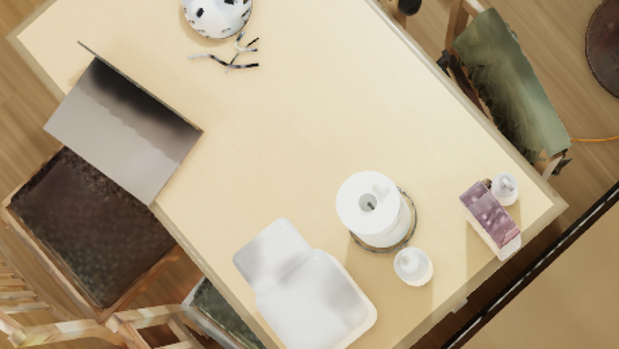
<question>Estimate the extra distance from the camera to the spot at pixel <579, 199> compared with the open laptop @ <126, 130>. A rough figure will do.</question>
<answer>Roughly 56 cm</answer>
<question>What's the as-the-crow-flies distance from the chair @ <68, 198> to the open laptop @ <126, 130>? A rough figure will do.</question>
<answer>Roughly 44 cm</answer>
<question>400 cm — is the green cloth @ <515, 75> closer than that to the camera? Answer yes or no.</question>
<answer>Yes</answer>
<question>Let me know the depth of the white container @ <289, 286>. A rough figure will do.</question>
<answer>Roughly 269 cm</answer>
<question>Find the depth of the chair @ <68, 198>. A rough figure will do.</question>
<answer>Roughly 337 cm</answer>
